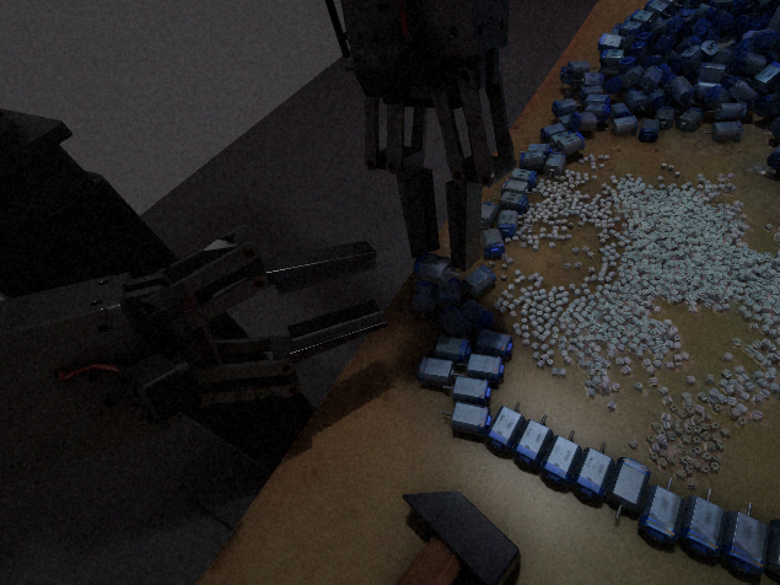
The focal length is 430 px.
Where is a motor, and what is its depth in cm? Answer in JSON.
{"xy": [430, 264], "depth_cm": 29.6}
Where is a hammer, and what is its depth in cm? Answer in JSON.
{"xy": [464, 520], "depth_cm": 24.2}
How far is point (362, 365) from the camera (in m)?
0.349
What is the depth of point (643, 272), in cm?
36.1
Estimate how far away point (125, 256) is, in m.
0.548
